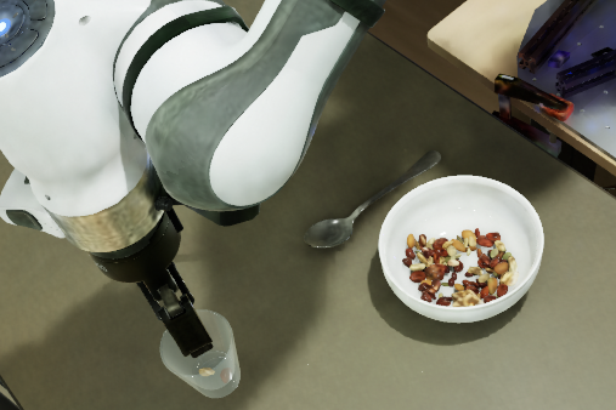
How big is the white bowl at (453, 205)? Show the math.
Actual span ≈ 16.2 cm
Opposite edges: (379, 249), (543, 249)
Span in pixels = 543 - 379 = 164 px
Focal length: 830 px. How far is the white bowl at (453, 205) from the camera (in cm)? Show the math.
Depth = focal length · actual span / span in pixels = 830 · 16.2 / 164 = 82.0 cm
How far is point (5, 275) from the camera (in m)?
1.028
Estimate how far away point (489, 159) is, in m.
0.957
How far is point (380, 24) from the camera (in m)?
2.397
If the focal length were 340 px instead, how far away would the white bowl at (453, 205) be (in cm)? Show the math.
Depth = focal length · actual span / span in pixels = 340 · 16.2 / 164 = 33.6 cm
